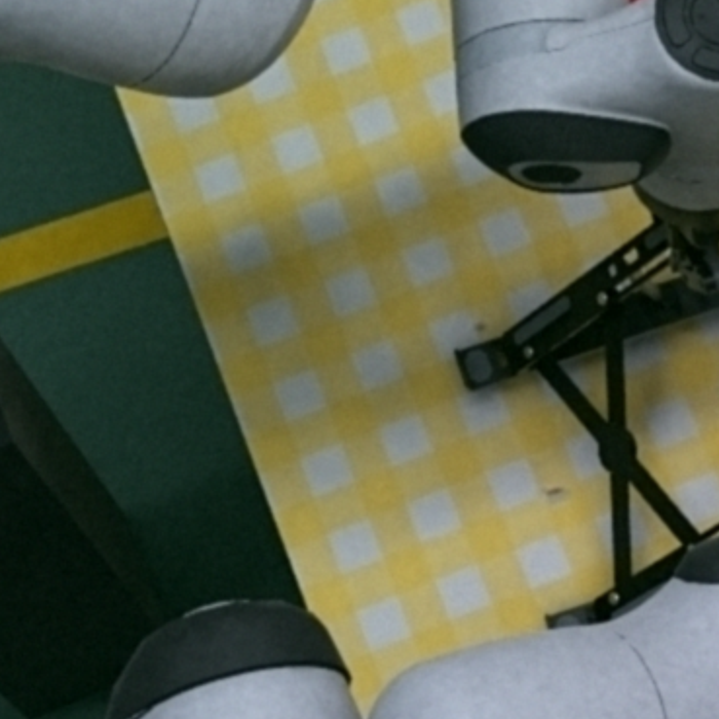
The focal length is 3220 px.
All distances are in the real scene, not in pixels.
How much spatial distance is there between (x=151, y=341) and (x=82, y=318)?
6.7 centimetres

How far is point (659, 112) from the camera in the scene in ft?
5.445

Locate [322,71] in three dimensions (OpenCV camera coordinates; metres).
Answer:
(-0.025, -0.196, 2.187)

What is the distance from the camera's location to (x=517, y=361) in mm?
2086

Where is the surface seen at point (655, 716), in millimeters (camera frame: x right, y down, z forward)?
(126, 152, 1374)

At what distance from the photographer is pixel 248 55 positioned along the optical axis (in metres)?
1.544

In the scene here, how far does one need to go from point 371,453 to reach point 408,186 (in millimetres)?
186

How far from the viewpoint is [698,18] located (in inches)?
64.30

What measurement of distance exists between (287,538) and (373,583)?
64mm

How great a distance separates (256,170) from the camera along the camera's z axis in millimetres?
2171

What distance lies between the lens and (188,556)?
9.332 ft

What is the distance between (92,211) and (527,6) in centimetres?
131.5

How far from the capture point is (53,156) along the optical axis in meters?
2.965

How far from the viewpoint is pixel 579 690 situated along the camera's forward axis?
1.366 meters

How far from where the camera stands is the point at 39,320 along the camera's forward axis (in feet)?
9.583

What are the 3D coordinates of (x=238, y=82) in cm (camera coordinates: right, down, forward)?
(-5.9, -13.4, 156.2)

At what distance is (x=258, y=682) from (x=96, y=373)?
1.518m
